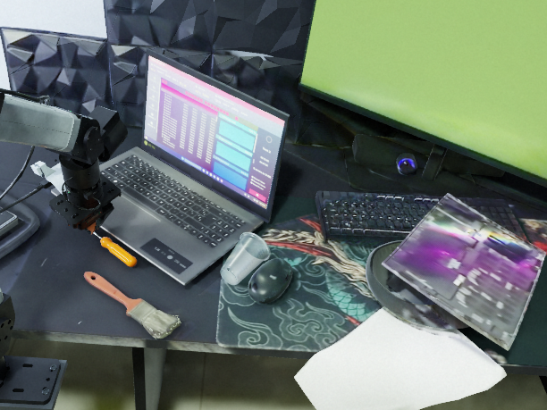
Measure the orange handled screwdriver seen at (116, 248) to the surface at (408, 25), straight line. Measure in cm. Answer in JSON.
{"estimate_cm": 71.9}
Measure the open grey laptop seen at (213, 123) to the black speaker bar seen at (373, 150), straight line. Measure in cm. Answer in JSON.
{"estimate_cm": 42.0}
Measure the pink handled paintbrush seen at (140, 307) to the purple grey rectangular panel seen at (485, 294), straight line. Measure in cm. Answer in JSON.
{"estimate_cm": 59.0}
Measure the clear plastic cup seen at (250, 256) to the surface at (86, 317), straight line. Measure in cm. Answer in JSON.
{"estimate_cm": 29.5}
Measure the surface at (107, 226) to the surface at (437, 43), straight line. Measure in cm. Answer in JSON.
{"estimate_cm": 73.7}
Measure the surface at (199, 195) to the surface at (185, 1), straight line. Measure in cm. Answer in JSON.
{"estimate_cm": 43.9}
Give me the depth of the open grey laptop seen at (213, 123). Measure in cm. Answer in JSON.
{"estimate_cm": 108.8}
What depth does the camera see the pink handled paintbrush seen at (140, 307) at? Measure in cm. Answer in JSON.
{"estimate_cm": 90.6}
